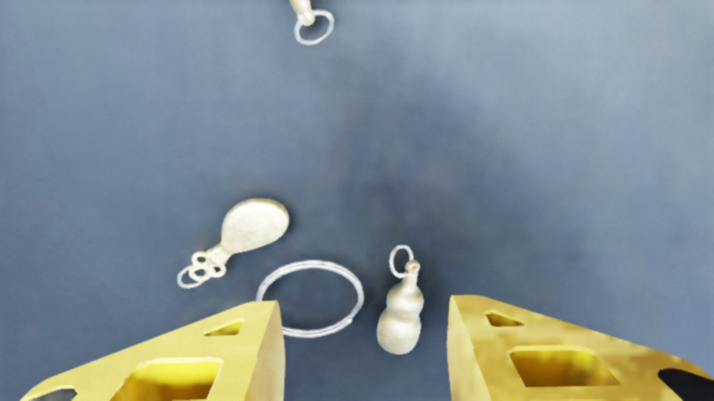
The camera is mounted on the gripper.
**which one is more distant the silver split ring at 303,332 or the brass charm at 267,217**
The silver split ring

**how far away is the silver split ring at 303,332 from the brass charm at 267,217
(in centimetres)**
4.2 centimetres

**Farther one, the spot at pixel 482,294 or the spot at pixel 615,60?**
The spot at pixel 482,294

**Please report the distance between the lens and the spot at pixel 654,71. (in centimetres)**
12.6 centimetres

